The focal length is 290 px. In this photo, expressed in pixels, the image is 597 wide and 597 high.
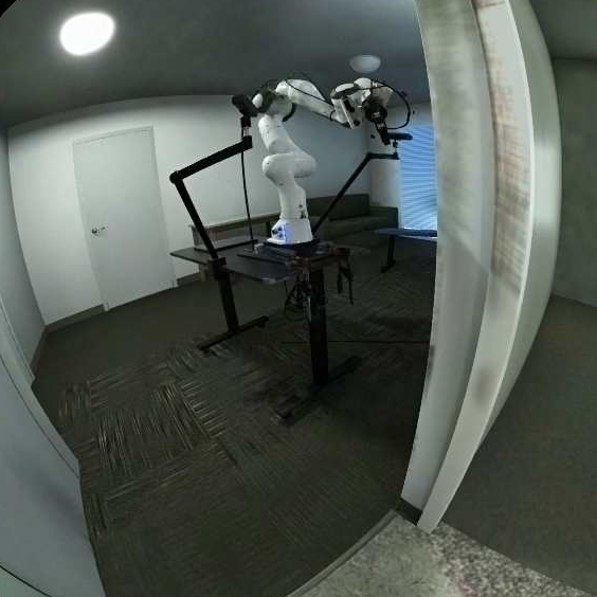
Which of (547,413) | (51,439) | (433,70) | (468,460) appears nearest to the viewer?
(433,70)

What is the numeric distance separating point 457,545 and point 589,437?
0.899 metres

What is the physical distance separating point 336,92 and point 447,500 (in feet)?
4.417

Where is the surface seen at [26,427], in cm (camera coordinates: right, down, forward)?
(-104.4, 47.4, 69.8)

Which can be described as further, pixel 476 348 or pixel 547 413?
pixel 547 413

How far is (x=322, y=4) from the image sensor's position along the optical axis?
137.7cm

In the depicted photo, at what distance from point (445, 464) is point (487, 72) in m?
0.817

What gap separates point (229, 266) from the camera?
4.120 feet

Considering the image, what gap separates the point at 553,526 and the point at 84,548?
5.599ft

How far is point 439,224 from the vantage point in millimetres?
467

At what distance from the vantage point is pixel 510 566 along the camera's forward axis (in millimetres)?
468

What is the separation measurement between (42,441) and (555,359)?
282.3 cm

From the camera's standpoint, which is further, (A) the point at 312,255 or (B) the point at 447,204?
(A) the point at 312,255

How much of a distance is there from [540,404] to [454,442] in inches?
42.63

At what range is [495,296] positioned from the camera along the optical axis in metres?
0.405

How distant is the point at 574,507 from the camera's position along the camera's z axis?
541 millimetres

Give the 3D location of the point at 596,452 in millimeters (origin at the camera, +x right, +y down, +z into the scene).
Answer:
(1360, 699, 696)

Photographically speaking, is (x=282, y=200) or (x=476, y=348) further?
(x=282, y=200)

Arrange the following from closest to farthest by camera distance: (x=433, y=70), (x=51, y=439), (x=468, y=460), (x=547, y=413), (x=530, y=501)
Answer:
1. (x=433, y=70)
2. (x=468, y=460)
3. (x=530, y=501)
4. (x=51, y=439)
5. (x=547, y=413)

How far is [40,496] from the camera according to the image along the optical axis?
1.767 ft

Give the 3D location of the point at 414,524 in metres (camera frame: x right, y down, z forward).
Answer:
(0.392, 0.779, 0.742)

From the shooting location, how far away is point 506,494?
733mm

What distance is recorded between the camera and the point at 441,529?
2.279ft
